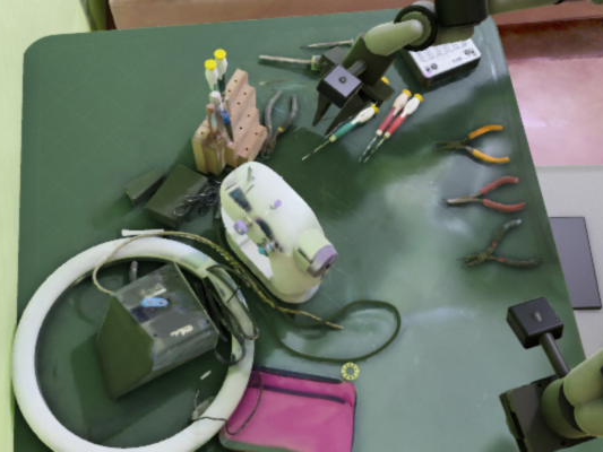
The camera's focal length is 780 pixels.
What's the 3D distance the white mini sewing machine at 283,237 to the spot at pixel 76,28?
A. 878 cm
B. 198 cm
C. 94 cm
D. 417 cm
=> C.
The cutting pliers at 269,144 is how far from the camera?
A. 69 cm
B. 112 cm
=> B.
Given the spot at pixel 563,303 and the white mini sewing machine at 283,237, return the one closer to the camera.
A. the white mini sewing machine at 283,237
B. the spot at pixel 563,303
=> A.
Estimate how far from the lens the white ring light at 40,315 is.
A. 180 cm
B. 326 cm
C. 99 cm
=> C.
